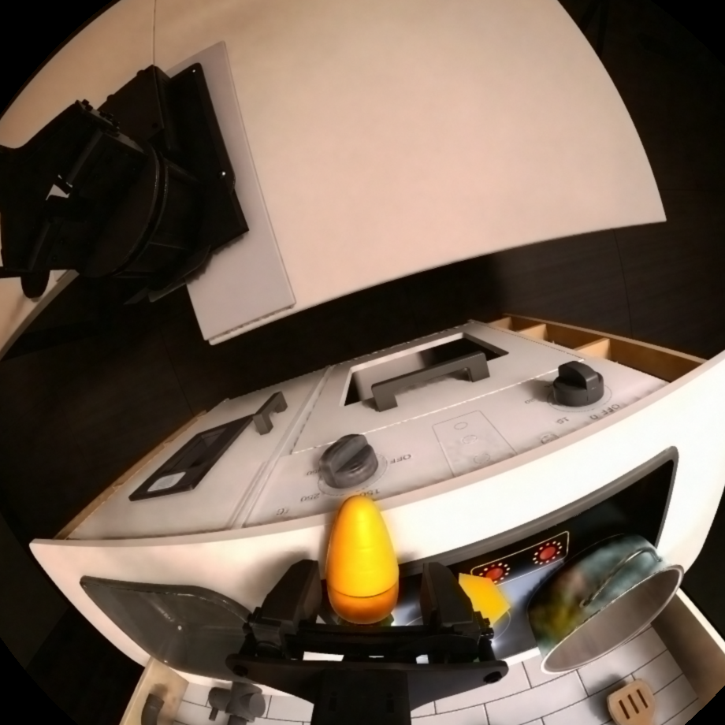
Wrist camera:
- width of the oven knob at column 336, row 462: 3.9 cm
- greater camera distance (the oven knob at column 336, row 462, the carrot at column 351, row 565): The oven knob
